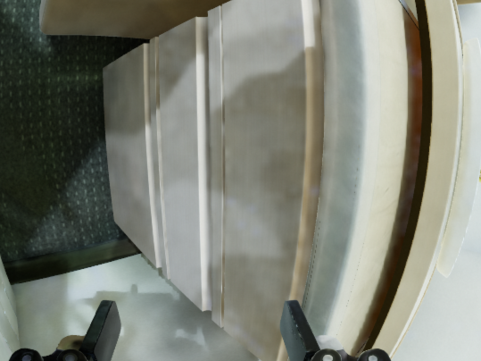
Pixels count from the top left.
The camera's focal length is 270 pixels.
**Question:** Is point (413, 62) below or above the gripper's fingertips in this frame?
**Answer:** above

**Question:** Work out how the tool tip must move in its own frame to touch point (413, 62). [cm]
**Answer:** 15.9 centimetres to the right / 14.4 centimetres up / 4.4 centimetres forward

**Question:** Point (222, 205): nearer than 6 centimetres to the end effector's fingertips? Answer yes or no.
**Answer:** no

